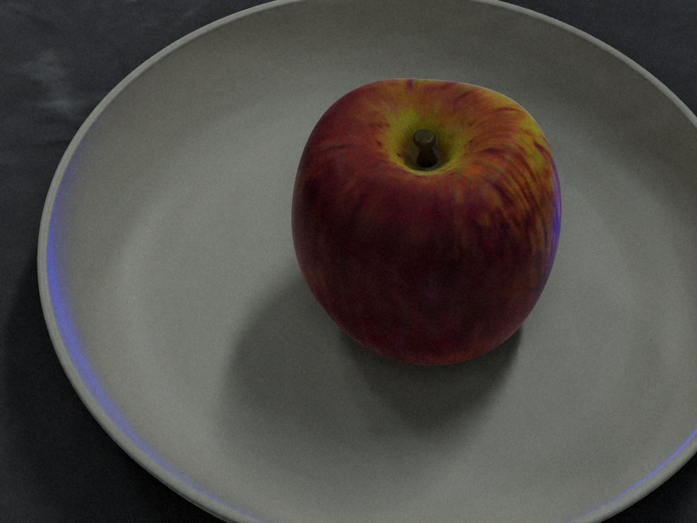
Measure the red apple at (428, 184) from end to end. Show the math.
Real span ≈ 7.4 cm
Opposite edges: (412, 363), (438, 79)
Span in the image = √((438 - 412)² + (363 - 79)²) = 285 px
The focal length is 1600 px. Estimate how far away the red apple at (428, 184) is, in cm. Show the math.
Depth = focal length × real span / span in the image = 1600 × 7.4 / 285 = 41.5 cm
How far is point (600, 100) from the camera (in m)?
0.49
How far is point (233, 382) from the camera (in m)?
0.43
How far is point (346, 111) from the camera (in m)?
0.41
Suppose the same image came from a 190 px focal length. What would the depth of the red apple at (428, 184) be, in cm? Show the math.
Depth = focal length × real span / span in the image = 190 × 7.4 / 285 = 4.9 cm
